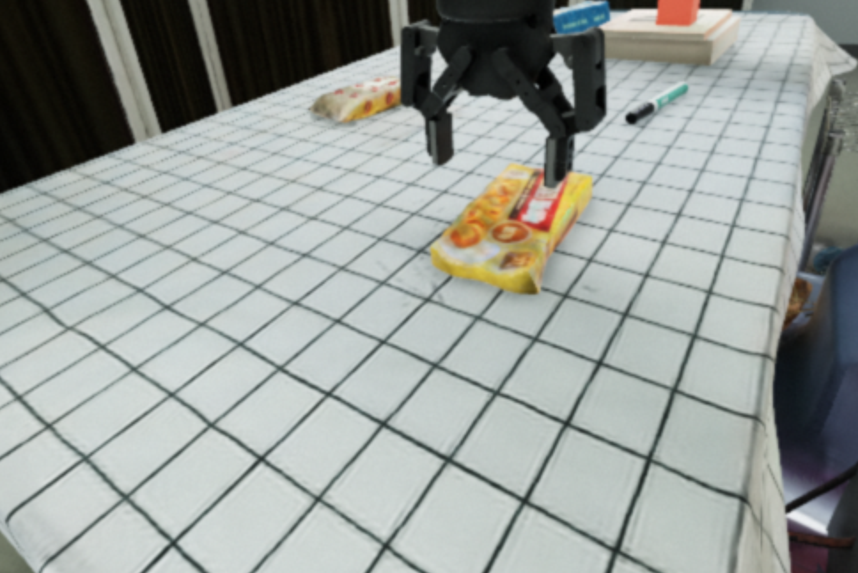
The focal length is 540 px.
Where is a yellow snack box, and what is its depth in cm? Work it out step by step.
Location: (529, 217)
Edge pixels: (473, 199), (557, 246)
Size in the image = √((557 - 473)² + (246 - 199)²) = 96 px
True size ≈ 7.7 cm
Depth = focal length × true size / size in the image = 540 × 7.7 / 96 = 43.3 cm
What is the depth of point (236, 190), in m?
0.54
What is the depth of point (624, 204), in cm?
44.9
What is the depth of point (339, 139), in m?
0.65
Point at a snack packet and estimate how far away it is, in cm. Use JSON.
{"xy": [371, 91], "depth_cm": 72.1}
